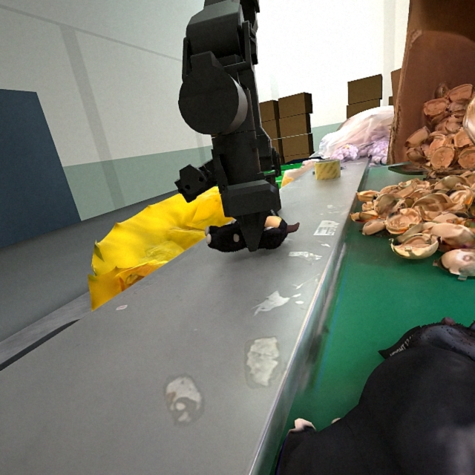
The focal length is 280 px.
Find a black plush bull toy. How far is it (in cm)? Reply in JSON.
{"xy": [231, 243], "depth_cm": 38.0}
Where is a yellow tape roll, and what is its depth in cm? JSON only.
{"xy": [333, 165], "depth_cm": 89.9}
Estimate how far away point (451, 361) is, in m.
0.133
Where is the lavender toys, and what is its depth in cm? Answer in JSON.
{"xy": [353, 155], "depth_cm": 127.1}
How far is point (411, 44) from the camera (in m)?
0.668
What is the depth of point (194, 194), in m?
0.348
